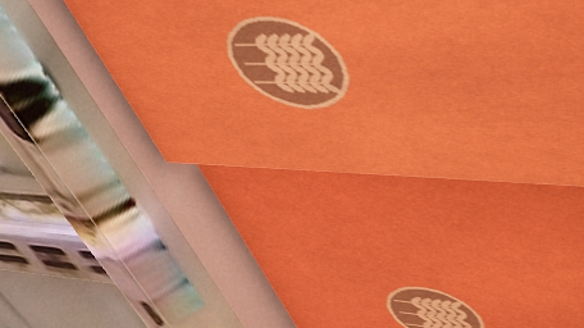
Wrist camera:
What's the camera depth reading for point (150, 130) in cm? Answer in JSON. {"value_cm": 50.8}
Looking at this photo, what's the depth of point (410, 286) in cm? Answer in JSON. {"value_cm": 56.0}
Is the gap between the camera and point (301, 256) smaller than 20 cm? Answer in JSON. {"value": false}
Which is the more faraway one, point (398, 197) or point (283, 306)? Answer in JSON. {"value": "point (283, 306)"}
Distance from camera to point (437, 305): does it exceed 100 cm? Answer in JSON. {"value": false}
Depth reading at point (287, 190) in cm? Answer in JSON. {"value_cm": 53.4}
